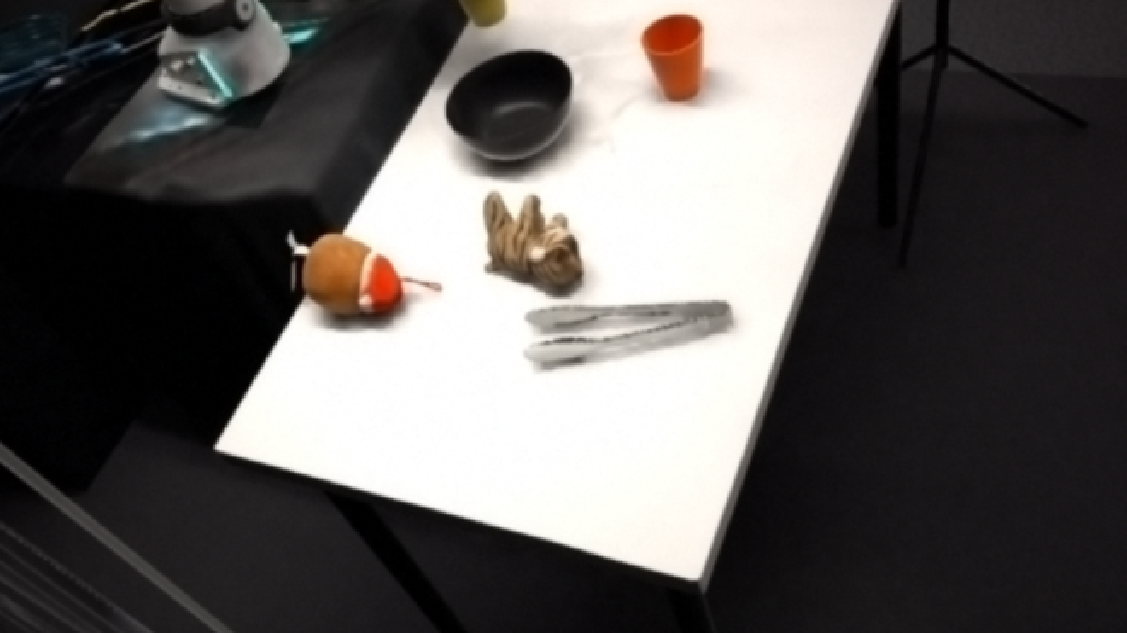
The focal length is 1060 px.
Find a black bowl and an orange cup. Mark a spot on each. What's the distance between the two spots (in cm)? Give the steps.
Black bowl: pixel (528, 101), depth ≈ 145.0 cm
Orange cup: pixel (682, 75), depth ≈ 132.6 cm
Difference across the image ≈ 18.6 cm
Depth difference = 145.0 - 132.6 = 12.4 cm
Distance = √(difference across the image² + depth difference²) = √(18.6² + 12.4²) = 22.4 cm
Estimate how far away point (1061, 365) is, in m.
1.804
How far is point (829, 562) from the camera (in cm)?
172.8
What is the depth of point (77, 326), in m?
2.221
